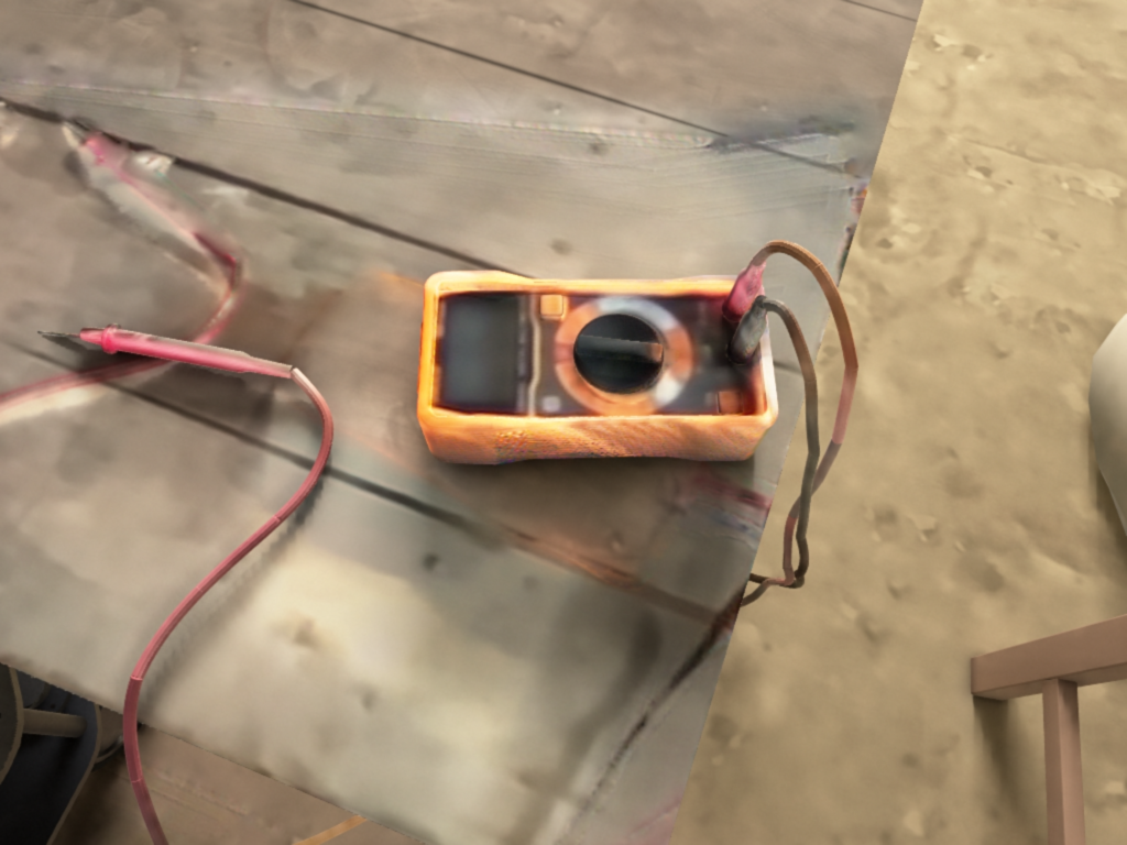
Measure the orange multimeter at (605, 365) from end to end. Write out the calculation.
Physical size ≈ 13.0 cm
Edges: (418, 371), (772, 360)
Size in the image = √((772 - 418)² + (371 - 360)²) = 354 px
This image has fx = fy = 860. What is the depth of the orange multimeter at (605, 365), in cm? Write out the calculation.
Distance from the camera = focal length · physical size / size in the image = 860 · 13.0 / 354 = 31.6 cm
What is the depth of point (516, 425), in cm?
30.5
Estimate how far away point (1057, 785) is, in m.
0.906
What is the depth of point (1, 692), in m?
0.728
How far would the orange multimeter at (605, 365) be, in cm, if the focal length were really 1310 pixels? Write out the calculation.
Distance from the camera = focal length · physical size / size in the image = 1310 · 13.0 / 354 = 48.1 cm
